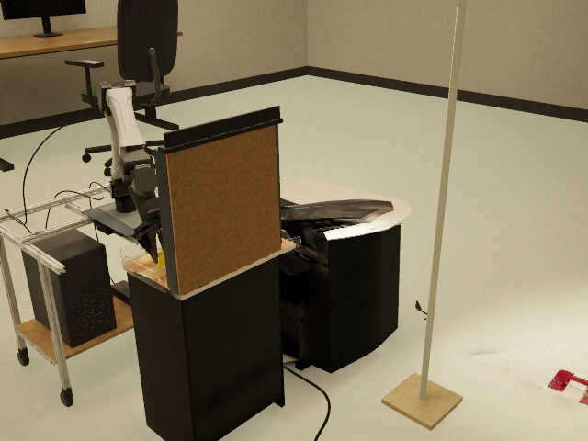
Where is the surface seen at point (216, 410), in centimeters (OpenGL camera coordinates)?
(-21.1, -51.5, -169.6)

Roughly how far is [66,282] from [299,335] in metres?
0.764

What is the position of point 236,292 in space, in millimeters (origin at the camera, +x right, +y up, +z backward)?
(-149, -188, -1625)

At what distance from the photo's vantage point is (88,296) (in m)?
1.903

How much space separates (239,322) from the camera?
5.466 feet

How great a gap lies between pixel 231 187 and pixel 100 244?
60.3cm

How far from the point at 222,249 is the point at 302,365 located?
70.2cm

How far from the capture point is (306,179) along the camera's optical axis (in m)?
2.359

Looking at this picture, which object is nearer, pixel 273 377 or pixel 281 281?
pixel 273 377

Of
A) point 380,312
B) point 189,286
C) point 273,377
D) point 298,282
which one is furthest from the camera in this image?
point 380,312

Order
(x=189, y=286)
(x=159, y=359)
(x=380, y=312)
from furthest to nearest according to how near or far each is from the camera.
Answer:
(x=380, y=312) → (x=159, y=359) → (x=189, y=286)

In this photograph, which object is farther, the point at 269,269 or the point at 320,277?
the point at 320,277

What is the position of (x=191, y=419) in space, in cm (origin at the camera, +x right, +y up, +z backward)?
(-26.8, -52.1, -163.6)

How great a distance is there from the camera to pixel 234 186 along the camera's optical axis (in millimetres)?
1515

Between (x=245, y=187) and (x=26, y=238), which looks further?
(x=26, y=238)

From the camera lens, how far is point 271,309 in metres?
1.749

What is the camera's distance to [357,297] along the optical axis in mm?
2044

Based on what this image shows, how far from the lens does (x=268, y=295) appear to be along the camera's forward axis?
1.724 m

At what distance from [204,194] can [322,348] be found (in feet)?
2.720

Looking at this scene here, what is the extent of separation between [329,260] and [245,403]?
48.8 centimetres

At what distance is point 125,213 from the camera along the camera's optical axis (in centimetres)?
187.4

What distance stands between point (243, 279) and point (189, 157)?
1.292 feet

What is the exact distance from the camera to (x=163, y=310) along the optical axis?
1.567m
